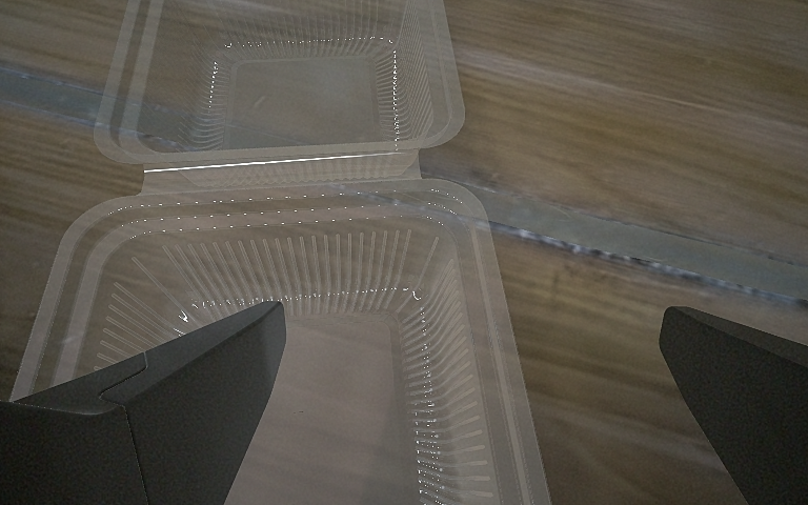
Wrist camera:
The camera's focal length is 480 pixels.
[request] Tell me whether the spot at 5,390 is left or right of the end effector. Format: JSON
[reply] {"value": "left"}
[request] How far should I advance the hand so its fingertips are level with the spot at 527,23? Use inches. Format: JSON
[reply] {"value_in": 8.1}
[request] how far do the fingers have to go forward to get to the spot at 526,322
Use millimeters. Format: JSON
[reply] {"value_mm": 69}
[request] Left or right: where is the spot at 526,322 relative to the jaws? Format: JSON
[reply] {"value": "right"}
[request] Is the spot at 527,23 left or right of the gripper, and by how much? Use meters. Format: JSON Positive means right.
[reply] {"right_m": 0.048}
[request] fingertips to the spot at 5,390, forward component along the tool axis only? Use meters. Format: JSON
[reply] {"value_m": 0.038}
